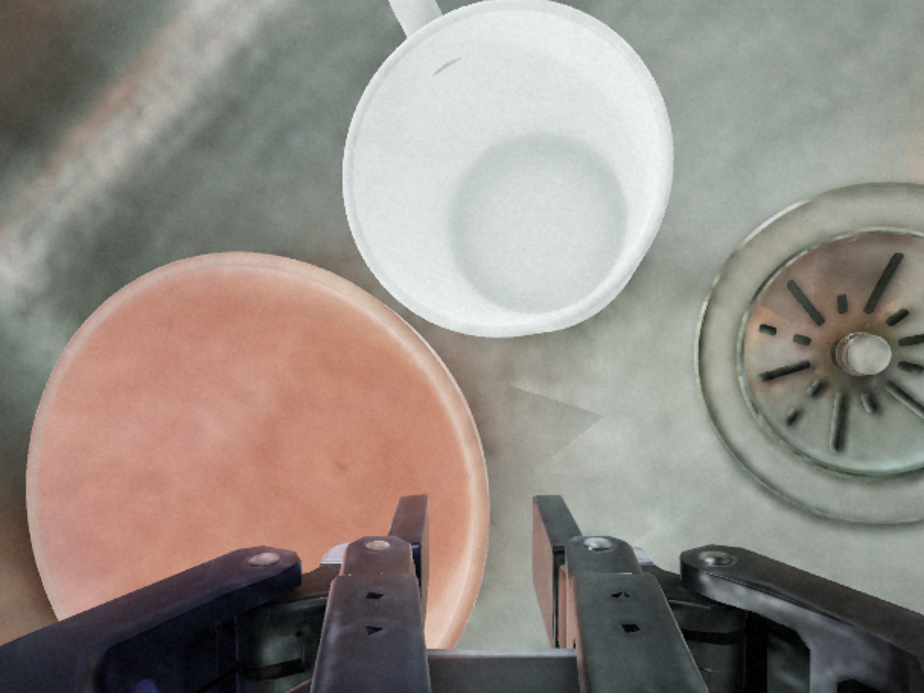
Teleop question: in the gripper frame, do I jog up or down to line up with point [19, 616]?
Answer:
down
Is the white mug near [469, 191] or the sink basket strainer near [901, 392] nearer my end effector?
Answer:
the white mug
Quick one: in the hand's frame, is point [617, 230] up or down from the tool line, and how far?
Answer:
up 84mm
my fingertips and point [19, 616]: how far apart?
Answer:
153mm
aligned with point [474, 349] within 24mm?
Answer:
no
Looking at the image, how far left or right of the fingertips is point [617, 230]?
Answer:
right 49mm
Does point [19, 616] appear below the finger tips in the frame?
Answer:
yes
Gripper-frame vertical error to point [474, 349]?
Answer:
up 42mm
